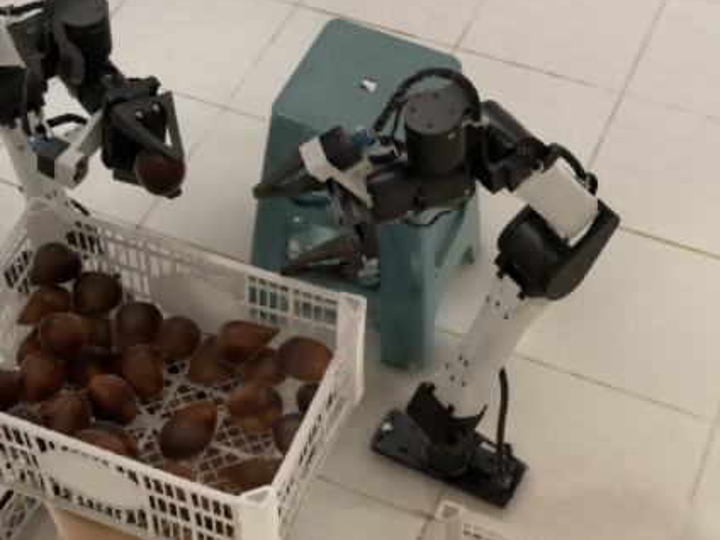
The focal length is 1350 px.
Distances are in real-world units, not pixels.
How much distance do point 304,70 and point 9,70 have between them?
0.38m

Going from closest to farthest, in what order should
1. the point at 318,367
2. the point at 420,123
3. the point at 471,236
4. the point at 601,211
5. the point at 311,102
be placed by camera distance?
the point at 420,123, the point at 318,367, the point at 601,211, the point at 311,102, the point at 471,236

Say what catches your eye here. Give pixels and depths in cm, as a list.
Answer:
- white crate (247,518): 125.0 cm

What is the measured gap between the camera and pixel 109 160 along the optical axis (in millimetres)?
1460

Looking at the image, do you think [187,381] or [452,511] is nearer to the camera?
[187,381]

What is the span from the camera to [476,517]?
160.5cm

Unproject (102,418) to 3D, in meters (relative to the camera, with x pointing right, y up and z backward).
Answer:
(-0.275, -0.159, -1.431)

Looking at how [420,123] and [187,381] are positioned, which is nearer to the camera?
[420,123]

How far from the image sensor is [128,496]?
4.373 feet

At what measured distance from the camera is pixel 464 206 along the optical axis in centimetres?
194.8

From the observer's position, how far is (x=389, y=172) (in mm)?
1335

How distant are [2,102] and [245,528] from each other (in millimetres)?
728

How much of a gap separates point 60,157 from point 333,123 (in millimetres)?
428

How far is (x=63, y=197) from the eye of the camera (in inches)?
72.15

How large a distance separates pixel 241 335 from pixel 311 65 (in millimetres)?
464

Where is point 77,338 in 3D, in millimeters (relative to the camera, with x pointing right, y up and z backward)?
(-303, -74, -1433)

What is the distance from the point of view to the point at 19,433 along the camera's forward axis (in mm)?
1350

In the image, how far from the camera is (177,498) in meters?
1.33
